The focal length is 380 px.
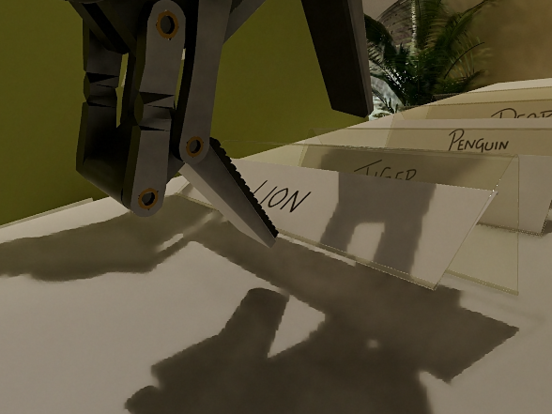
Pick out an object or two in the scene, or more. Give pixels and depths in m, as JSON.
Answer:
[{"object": "lion name plate stand", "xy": [477, 235], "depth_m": 0.151}]

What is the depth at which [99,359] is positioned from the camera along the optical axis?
0.149m

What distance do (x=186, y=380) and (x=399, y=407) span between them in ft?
0.226

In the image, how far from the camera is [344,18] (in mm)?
148

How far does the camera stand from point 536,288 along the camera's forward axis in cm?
15.0

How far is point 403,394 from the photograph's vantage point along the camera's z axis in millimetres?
112

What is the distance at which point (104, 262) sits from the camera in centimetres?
24.2

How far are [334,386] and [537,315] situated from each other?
78mm

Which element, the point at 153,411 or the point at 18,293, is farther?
the point at 18,293

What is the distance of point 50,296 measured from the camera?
20.7cm

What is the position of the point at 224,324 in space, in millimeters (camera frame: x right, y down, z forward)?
(-21, 49, 158)

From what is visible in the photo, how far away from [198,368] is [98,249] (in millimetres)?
166

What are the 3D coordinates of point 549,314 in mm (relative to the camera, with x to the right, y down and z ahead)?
(96, 38, 136)

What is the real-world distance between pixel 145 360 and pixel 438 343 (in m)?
0.106

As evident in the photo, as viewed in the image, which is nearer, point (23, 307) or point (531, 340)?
point (531, 340)

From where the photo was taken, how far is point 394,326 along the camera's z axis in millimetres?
141

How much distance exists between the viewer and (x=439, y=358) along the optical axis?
0.123 meters

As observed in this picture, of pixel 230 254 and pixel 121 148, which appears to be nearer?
pixel 121 148
